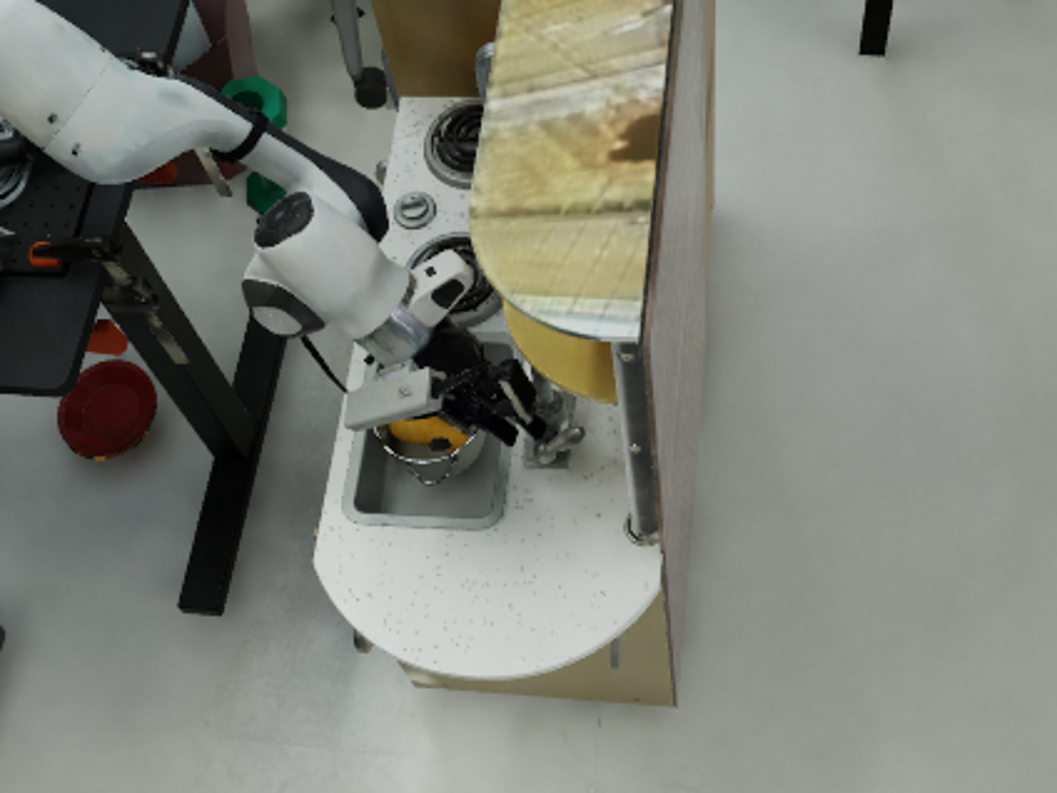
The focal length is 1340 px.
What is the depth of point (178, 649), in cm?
209.4
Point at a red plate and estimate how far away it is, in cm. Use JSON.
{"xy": [110, 397], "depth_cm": 225.9}
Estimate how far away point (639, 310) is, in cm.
105.6
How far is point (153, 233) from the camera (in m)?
2.415
